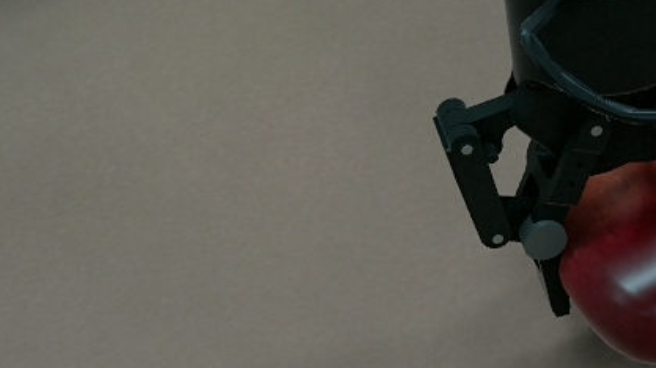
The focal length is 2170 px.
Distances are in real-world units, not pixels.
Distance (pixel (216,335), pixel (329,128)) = 5.9 in
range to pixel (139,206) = 40.4 in
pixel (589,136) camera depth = 32.0 in
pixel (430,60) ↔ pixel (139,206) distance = 6.7 in
